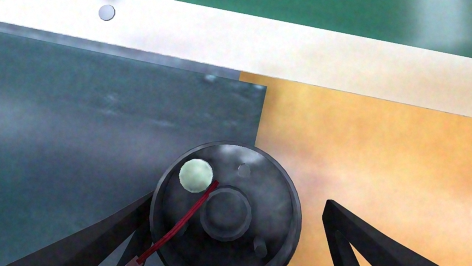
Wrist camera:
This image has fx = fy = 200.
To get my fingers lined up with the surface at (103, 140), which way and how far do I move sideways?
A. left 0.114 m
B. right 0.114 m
A. left 0.114 m
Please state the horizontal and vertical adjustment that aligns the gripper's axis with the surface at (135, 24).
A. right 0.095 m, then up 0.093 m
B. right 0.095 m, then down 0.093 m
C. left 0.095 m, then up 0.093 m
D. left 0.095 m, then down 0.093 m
C. left 0.095 m, then up 0.093 m
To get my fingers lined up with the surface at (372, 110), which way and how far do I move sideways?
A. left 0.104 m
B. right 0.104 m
B. right 0.104 m
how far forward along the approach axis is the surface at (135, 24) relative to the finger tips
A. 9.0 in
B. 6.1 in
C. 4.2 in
C. 4.2 in
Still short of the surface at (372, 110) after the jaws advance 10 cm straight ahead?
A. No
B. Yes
A. No
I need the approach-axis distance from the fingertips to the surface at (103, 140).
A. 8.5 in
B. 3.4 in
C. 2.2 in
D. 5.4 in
C. 2.2 in
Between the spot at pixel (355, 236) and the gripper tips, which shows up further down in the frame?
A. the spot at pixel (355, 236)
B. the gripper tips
A. the spot at pixel (355, 236)
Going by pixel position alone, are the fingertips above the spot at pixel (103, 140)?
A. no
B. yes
A. no
